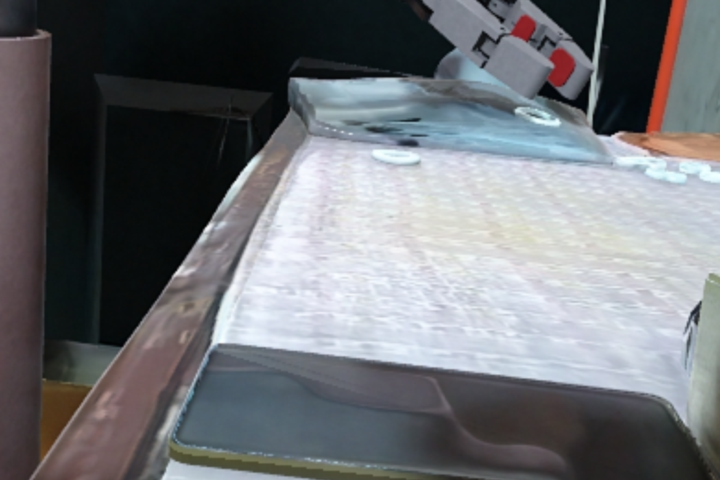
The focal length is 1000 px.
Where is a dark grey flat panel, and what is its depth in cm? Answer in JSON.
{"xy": [325, 396], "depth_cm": 33.0}
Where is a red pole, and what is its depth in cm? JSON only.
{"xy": [672, 32], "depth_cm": 130.4}
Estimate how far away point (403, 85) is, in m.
1.050
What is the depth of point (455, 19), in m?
0.909
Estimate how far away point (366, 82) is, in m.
1.063
